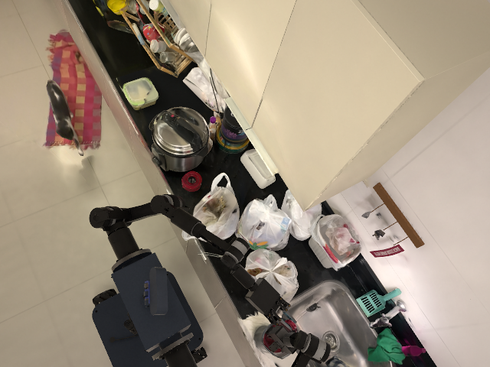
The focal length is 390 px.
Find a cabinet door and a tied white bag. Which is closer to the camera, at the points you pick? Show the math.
Cabinet door: pixel (239, 56), depth ≈ 131.5 cm
Tied white bag: pixel (259, 215), depth ≈ 168.8 cm
Compare the depths: 131.5 < 168.8
Closer: cabinet door
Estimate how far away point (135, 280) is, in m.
1.451
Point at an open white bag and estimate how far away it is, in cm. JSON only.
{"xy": [219, 222], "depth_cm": 167.7}
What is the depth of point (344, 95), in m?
0.935
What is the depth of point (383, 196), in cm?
145.1
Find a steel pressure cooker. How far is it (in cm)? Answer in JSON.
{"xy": [163, 156], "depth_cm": 175.2}
